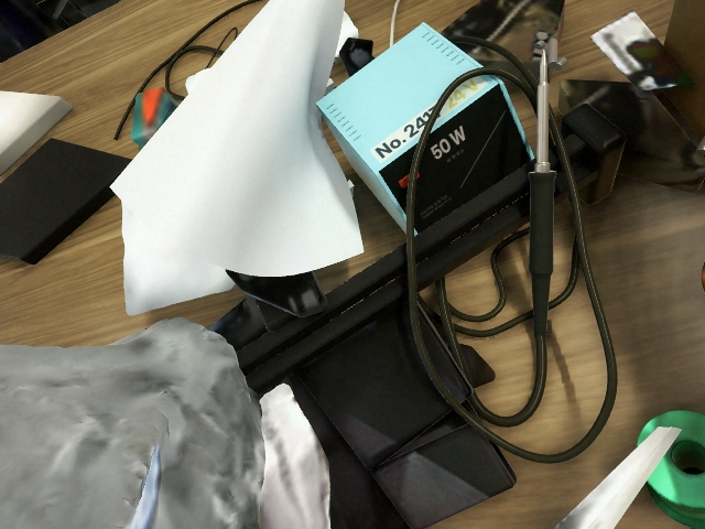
* **lens-to-spot at pixel (x=68, y=158) distance:** 59.7 cm
* **distant one of the soldering iron at (x=540, y=260), the spot at pixel (x=684, y=428):** The soldering iron at (x=540, y=260)
* **dist the curled white paper sheet at (x=230, y=171) to the soldering iron at (x=540, y=260):** 20.9 cm
* **the spot at pixel (x=452, y=56) distance to camera:** 33.8 cm
* **the spot at pixel (x=32, y=238) range from camera:** 55.2 cm
* **front-most of the spot at pixel (x=399, y=153), the curled white paper sheet at (x=230, y=171):** The curled white paper sheet at (x=230, y=171)
* **closer one (the spot at pixel (x=107, y=317), the spot at pixel (x=682, y=425)):** The spot at pixel (x=682, y=425)
* **direct distance the spot at pixel (x=107, y=317)–the spot at pixel (x=399, y=153):** 36.8 cm
